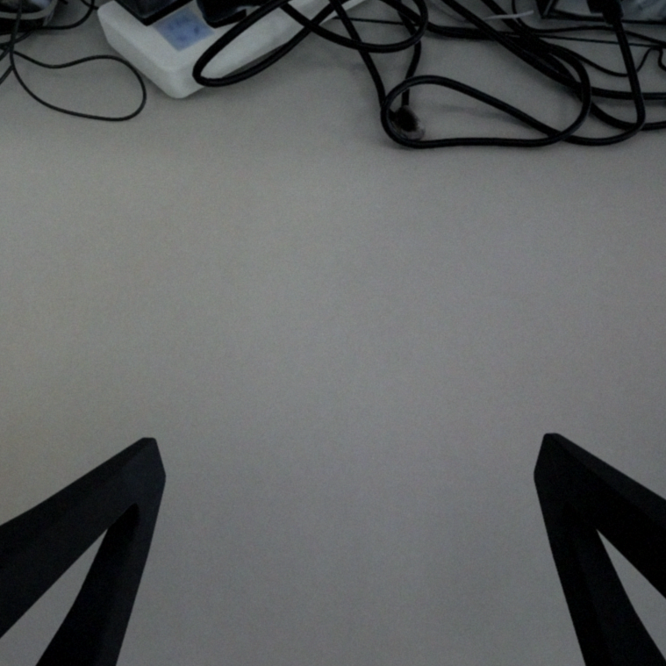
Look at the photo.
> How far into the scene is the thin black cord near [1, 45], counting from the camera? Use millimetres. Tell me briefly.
The depth of the thin black cord near [1, 45] is 365 millimetres.
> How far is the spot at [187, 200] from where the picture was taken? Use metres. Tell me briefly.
The spot at [187, 200] appears at a camera distance of 0.336 metres.
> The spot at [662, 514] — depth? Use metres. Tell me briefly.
The distance between the lens and the spot at [662, 514] is 0.072 metres.
